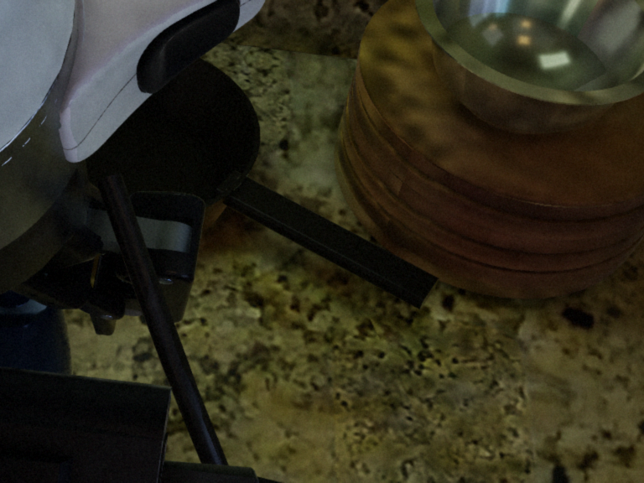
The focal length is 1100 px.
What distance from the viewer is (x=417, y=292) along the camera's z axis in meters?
0.559

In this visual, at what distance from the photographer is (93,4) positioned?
0.231 m

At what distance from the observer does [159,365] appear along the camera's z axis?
549 mm

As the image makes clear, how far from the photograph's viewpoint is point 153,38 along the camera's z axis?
238 mm

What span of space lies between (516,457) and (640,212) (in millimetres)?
147

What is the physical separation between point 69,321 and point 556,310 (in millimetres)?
265

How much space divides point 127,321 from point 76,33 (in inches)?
13.97

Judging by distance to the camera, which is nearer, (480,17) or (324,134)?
(480,17)

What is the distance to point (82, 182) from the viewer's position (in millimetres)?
300

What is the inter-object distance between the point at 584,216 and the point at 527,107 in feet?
0.224

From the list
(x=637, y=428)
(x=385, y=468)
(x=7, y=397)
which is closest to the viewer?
(x=7, y=397)

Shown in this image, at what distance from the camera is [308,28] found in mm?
715

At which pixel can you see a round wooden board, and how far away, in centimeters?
(475, 271), 59.5 centimeters

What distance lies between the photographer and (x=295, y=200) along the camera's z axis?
25.19 inches

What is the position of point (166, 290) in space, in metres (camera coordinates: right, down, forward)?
(-0.048, 0.015, 0.338)

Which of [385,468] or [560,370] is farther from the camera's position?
[560,370]

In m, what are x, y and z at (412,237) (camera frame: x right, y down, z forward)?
(0.050, -0.002, 0.599)

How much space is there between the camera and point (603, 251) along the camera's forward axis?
0.598 metres
